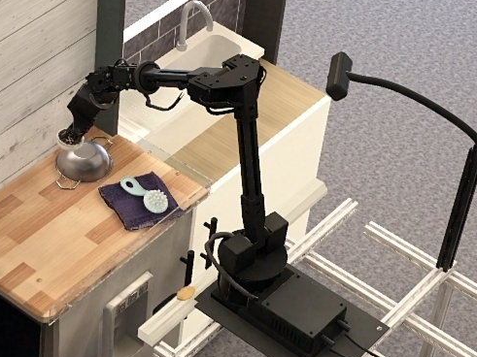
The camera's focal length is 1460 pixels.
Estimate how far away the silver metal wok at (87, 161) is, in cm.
246.0
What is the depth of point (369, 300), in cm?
232.3
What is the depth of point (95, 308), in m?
2.37
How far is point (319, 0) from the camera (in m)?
3.86
